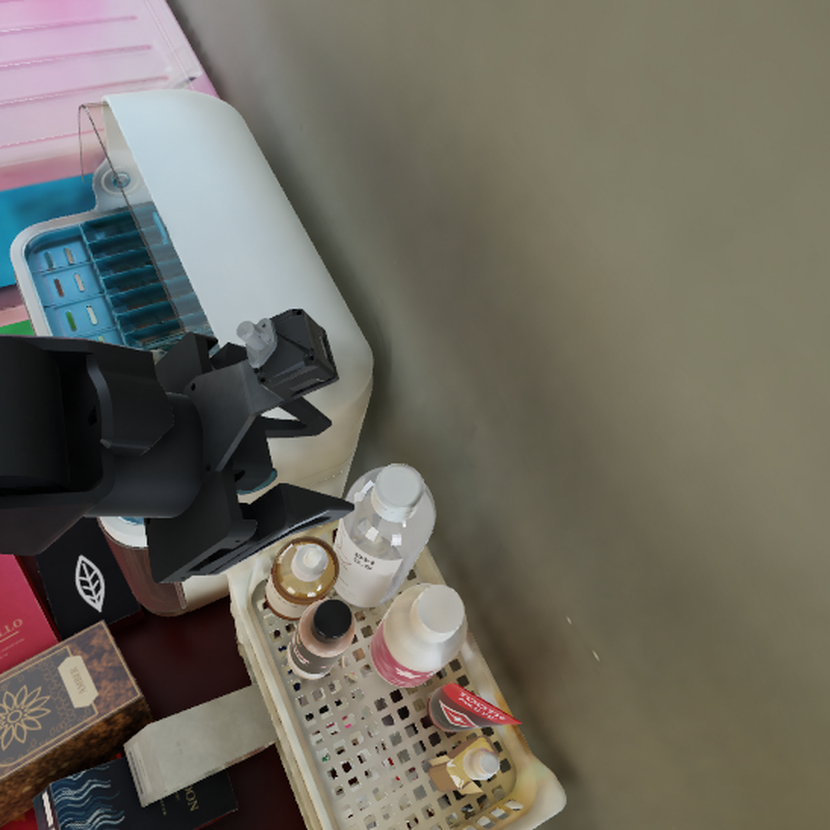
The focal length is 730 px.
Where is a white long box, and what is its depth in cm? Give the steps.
Location: (200, 750)
Edge pixels: (183, 710), (213, 773)
Apparent span = √((213 − 183)² + (773 − 710)²) = 70 px
Actual span ≈ 7.0 cm
Depth = focal length × actual span / apparent span = 730 × 7.0 / 70 = 73.0 cm
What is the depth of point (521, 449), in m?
0.47
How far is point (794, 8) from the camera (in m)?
0.23
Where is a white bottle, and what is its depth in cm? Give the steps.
Location: (397, 645)
Edge pixels: (387, 609), (444, 666)
Apparent span = √((444 − 387)² + (666 − 609)²) = 81 px
Actual span ≈ 5.5 cm
Depth = focal length × actual span / apparent span = 730 × 5.5 / 81 = 49.6 cm
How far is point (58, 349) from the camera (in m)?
0.29
